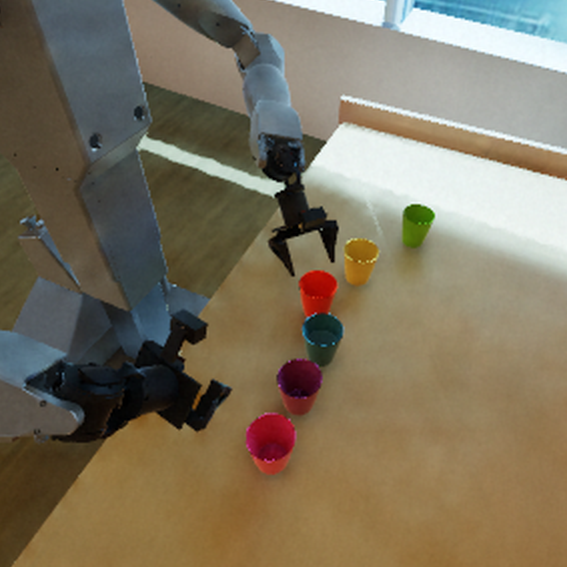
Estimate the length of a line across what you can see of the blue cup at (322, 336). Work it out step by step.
Real size ≈ 10.2 cm
Opposite edges: (322, 312), (322, 366)
Size in pixels = 366 - 312 = 54 px
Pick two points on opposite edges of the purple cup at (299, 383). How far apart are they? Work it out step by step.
Real size ≈ 9.5 cm
Opposite edges: (299, 359), (299, 414)
Size in pixels = 414 - 359 = 55 px
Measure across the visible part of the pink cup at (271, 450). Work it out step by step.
Real size ≈ 9.4 cm
Opposite edges: (271, 412), (271, 474)
Size in pixels = 474 - 412 = 62 px
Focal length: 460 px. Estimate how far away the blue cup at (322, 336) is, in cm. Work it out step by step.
Depth = focal length * real size / size in pixels = 460 * 10.2 / 54 = 86.9 cm
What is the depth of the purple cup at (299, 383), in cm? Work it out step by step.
Depth = focal length * real size / size in pixels = 460 * 9.5 / 55 = 79.5 cm
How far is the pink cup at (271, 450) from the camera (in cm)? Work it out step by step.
Depth = focal length * real size / size in pixels = 460 * 9.4 / 62 = 69.7 cm
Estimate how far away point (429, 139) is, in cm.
150.3
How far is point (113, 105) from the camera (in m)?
0.841
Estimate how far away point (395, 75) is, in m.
2.386
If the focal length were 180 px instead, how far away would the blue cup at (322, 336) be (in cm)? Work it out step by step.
Depth = focal length * real size / size in pixels = 180 * 10.2 / 54 = 34.0 cm
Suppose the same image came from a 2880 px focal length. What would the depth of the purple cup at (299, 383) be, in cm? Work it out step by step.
Depth = focal length * real size / size in pixels = 2880 * 9.5 / 55 = 497.5 cm
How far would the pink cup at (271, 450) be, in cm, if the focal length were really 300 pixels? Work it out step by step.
Depth = focal length * real size / size in pixels = 300 * 9.4 / 62 = 45.5 cm
